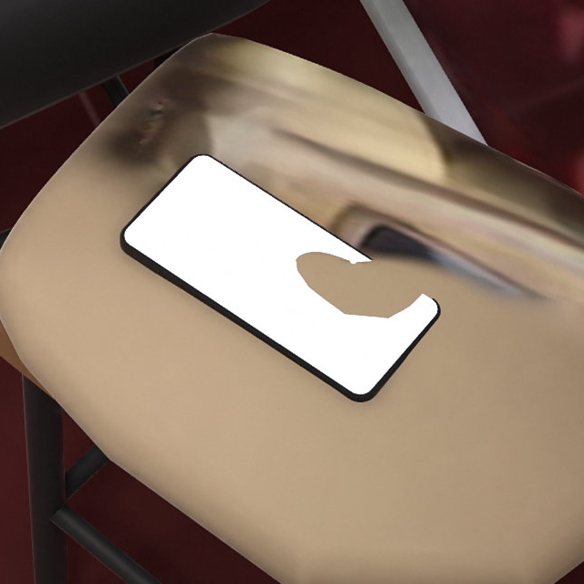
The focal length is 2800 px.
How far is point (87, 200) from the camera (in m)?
1.50
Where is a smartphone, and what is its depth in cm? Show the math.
Location: (187, 232)
Endpoints: (154, 194), (406, 358)
Span in the image = √((406 − 154)² + (358 − 194)²) = 301 px
Physical span ≈ 16.2 cm
Distance from the camera = focal length × physical span ÷ span in the image = 2800 × 16.2 ÷ 301 = 150.7 cm
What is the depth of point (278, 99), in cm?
153.0
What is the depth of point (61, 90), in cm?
161.1
